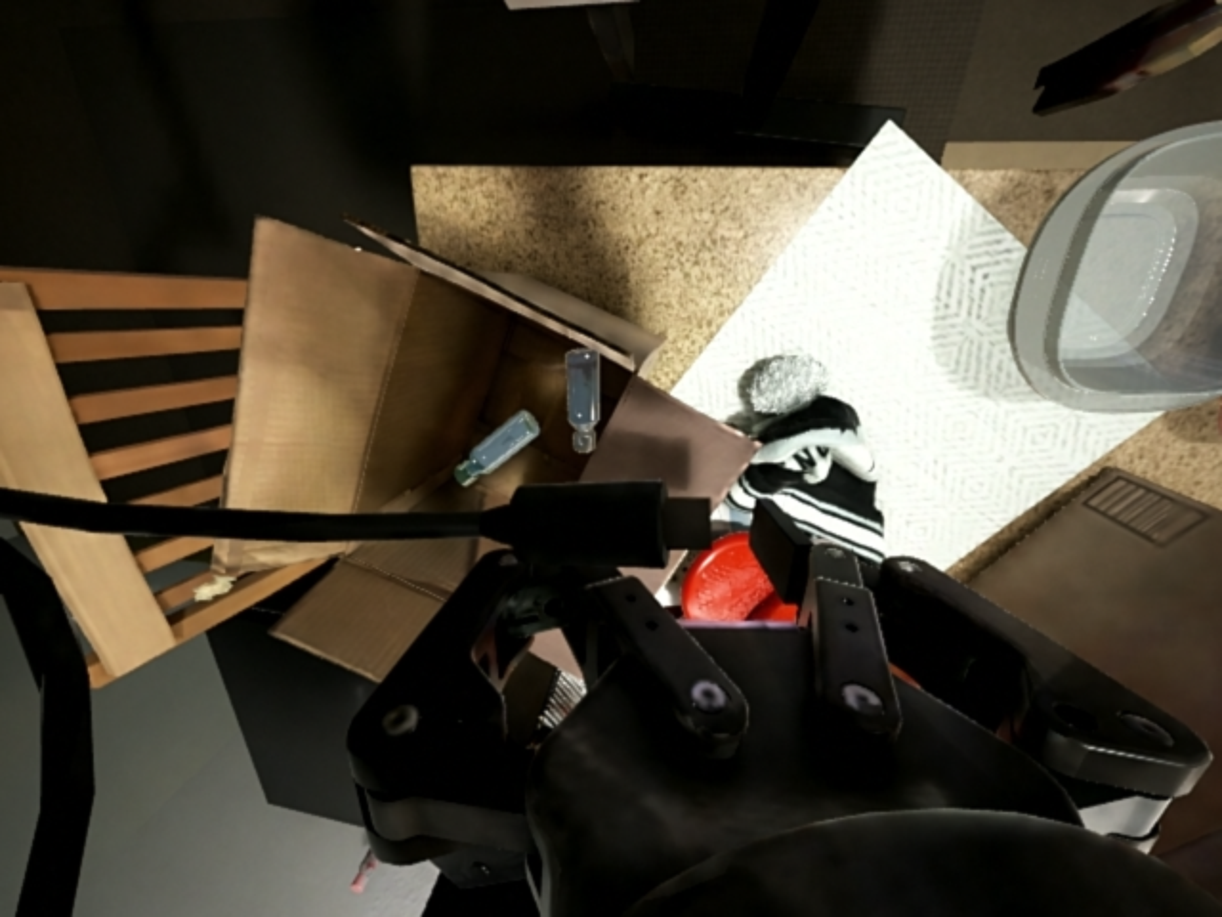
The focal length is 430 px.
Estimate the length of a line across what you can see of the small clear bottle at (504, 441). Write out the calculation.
Physical span ≈ 11.8 cm
Endpoints: (458, 479), (534, 418)
Span in the image = sqrt((534 - 458)^2 + (479 - 418)^2) = 97 px
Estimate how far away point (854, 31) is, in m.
0.97
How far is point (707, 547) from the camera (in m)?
0.07
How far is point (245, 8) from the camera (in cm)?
115.0
